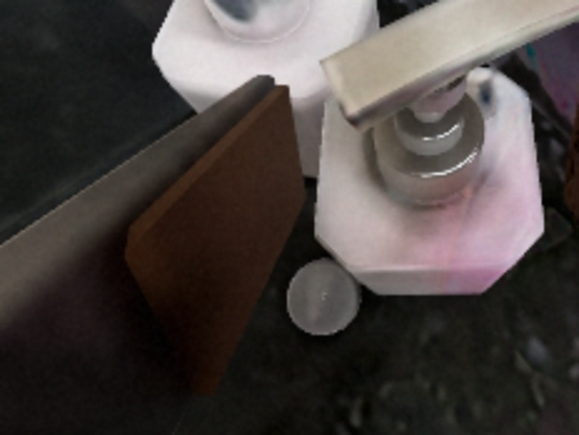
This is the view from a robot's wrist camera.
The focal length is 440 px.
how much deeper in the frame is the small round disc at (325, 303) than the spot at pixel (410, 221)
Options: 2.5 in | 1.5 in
2.5 in

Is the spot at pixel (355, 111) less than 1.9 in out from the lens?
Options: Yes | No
No

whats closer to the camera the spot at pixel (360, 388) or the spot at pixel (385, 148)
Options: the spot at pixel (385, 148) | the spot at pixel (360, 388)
the spot at pixel (385, 148)

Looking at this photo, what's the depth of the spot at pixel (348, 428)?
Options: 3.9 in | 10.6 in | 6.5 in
6.5 in

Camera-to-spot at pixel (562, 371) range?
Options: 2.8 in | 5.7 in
5.7 in

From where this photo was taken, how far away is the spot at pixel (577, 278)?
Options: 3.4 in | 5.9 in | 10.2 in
5.9 in

